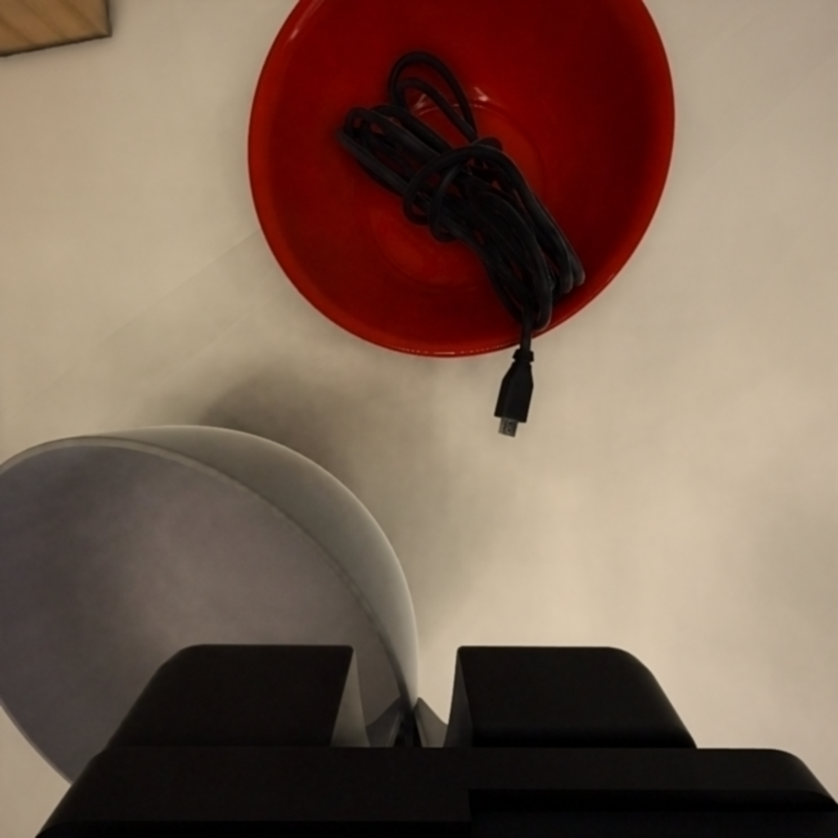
[request] left/right + up/down from the gripper's centerline to the black cable at x=471, y=181
A. left 2.4 centimeters; down 16.9 centimeters B. left 2.4 centimeters; up 16.9 centimeters C. right 2.4 centimeters; down 16.9 centimeters D. right 2.4 centimeters; up 16.9 centimeters
[reply] D
[request] The black cable at x=471, y=181 — how far ahead of the fingertips along the approach axis?
A. 2.7 centimeters B. 7.4 centimeters C. 4.5 centimeters
[reply] B
